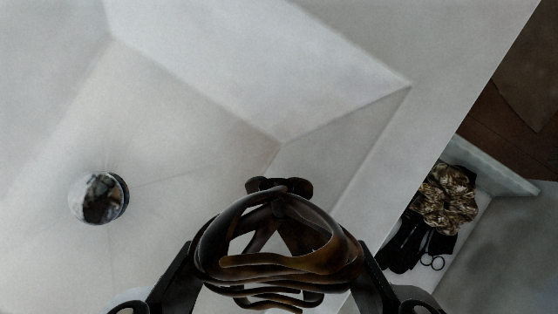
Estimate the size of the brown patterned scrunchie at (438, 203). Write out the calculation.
True size ≈ 10.2 cm
Edge pixels: (427, 224), (467, 177)
Size in pixels = √((467 − 427)² + (224 − 177)²) = 62 px
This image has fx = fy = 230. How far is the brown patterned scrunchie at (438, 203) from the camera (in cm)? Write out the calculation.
Depth = focal length × true size / size in pixels = 230 × 10.2 / 62 = 37.8 cm
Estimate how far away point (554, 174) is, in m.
1.089
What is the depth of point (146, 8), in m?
0.249
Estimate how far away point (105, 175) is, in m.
0.294
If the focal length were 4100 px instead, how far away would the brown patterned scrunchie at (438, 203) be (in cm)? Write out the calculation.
Depth = focal length × true size / size in pixels = 4100 × 10.2 / 62 = 674.5 cm
